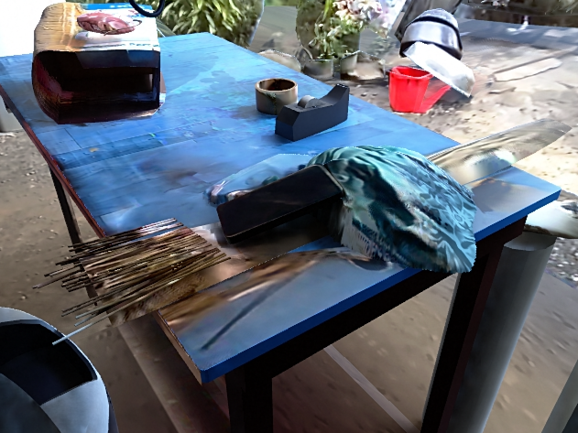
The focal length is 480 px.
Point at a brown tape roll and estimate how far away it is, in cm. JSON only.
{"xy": [276, 95], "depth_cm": 92.2}
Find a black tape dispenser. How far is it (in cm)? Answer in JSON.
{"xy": [315, 120], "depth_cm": 86.3}
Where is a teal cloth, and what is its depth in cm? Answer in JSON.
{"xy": [368, 220], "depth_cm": 57.3}
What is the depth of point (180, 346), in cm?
45.2
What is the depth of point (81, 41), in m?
0.897
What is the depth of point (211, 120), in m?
0.911
